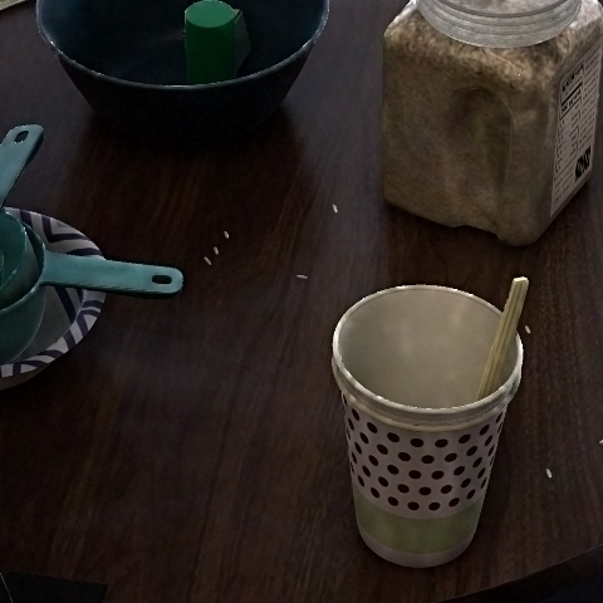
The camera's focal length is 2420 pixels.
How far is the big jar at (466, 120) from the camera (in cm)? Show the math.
True size ≈ 12.6 cm
Edges: (381, 119), (596, 124)
Size in the image = √((596 − 381)² + (124 − 119)²) = 215 px
Depth = focal length × true size ÷ size in the image = 2420 × 12.6 ÷ 215 = 141.8 cm
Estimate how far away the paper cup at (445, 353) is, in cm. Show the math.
True size ≈ 8.9 cm
Edges: (334, 353), (522, 353)
Size in the image = 522 − 334 = 188 px
Depth = focal length × true size ÷ size in the image = 2420 × 8.9 ÷ 188 = 114.6 cm
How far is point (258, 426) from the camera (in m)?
1.274
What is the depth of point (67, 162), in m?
1.444
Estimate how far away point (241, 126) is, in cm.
144.4
